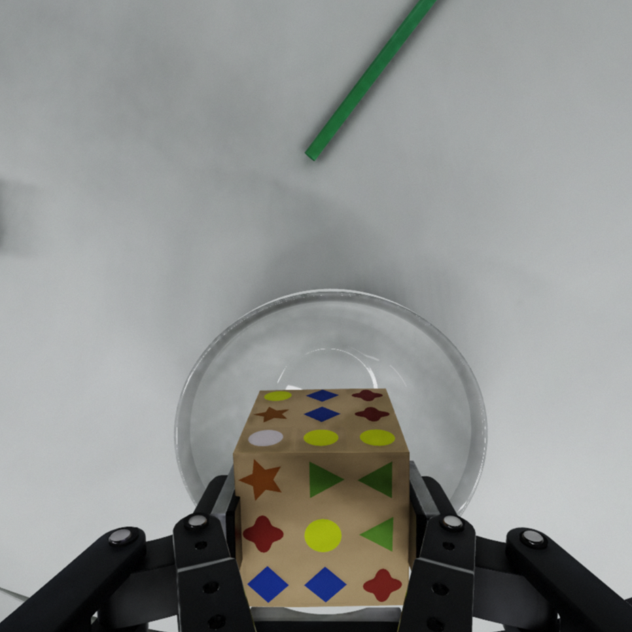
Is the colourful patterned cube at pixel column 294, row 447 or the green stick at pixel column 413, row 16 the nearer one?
colourful patterned cube
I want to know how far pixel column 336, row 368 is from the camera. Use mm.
277
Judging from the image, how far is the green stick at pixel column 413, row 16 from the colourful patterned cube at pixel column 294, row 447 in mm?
242
